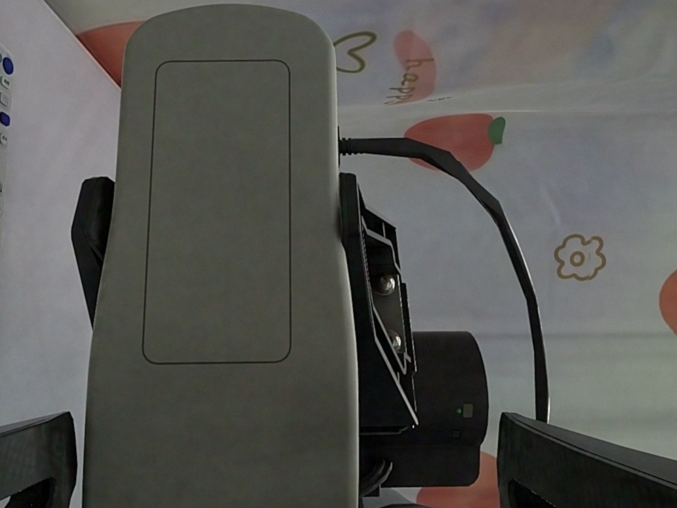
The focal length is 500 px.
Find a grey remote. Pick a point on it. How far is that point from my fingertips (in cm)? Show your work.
Where the fingertips would meet: at (282, 447), depth ~ 9.1 cm
Grey remote: at (197, 482), depth ~ 8.7 cm
Forward = object depth - fingertip depth = 8.7 - 9.1 = -0.4 cm
Right of the fingertips ~ -1.4 cm
Down from the fingertips ~ 0.4 cm
Total distance = sqrt(forward**2 + right**2 + down**2) = sqrt((-0.4)**2 + (-1.4)**2 + 0.4**2) = 1.5 cm
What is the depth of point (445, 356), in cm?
23.9
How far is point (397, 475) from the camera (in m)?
0.243
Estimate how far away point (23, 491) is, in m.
0.083
